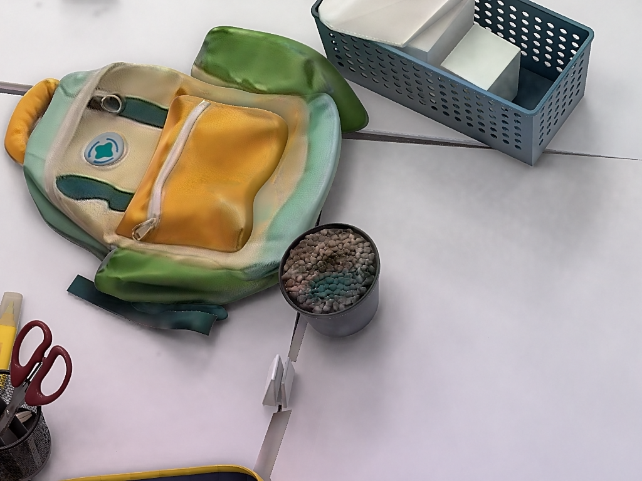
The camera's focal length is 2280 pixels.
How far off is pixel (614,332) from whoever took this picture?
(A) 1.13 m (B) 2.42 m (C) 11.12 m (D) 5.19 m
(B) 2.42 m
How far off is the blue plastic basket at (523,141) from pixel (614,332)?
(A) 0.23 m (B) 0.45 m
(A) 0.23 m
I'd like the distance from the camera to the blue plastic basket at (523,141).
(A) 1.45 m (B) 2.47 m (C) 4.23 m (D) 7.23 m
(B) 2.47 m
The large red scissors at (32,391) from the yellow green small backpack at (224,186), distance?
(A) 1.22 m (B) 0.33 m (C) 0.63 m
(B) 0.33 m
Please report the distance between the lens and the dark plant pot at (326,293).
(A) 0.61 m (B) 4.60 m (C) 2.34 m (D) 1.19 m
(C) 2.34 m
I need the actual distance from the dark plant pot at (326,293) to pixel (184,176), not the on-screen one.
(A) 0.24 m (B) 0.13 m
(A) 0.24 m
